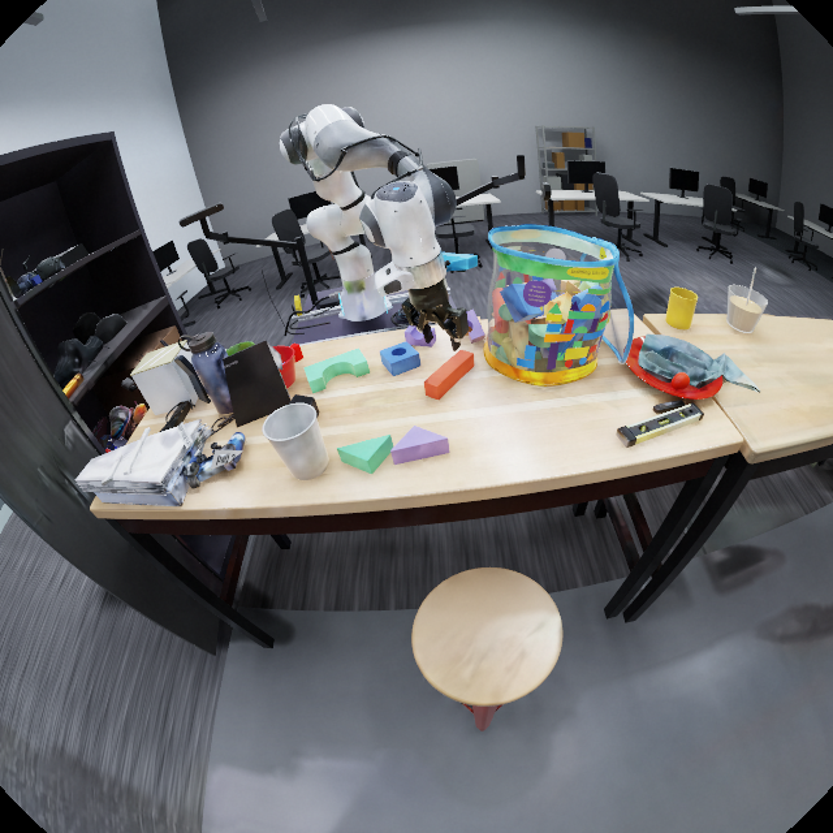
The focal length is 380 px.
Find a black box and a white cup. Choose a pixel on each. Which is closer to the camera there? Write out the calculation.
Black box: pixel (254, 392), depth: about 82.1 cm
White cup: pixel (293, 426), depth: about 70.8 cm
Comparison: 70.8 < 82.1
Closer: white cup
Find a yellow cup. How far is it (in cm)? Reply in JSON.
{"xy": [686, 302], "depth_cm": 86.8}
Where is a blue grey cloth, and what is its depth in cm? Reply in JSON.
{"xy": [672, 353], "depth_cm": 79.9}
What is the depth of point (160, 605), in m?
1.073
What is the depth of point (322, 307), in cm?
147.4
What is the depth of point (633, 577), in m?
1.048
